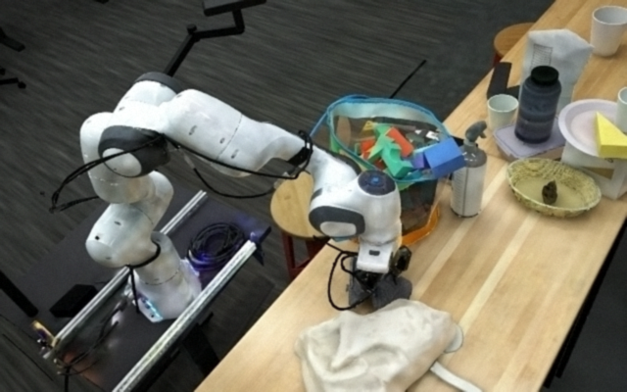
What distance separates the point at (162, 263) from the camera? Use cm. 128
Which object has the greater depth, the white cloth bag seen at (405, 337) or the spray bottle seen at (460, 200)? spray bottle
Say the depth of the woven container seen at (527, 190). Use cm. 145
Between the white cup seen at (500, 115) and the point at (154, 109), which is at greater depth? white cup seen at (500, 115)
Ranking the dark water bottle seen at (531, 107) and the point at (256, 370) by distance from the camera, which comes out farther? dark water bottle seen at (531, 107)
